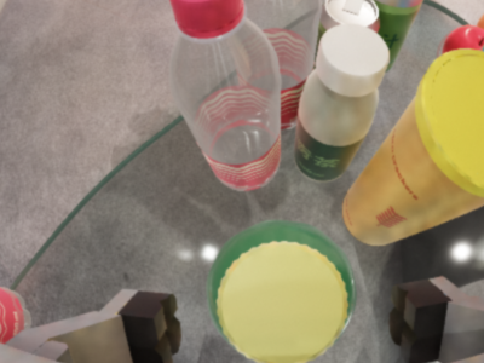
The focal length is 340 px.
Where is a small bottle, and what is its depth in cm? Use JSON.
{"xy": [357, 51], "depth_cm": 17.5}
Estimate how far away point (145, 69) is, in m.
0.83
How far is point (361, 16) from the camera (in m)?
0.26
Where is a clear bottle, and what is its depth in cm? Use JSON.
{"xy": [213, 30], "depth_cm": 13.0}
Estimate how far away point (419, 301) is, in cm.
6.8
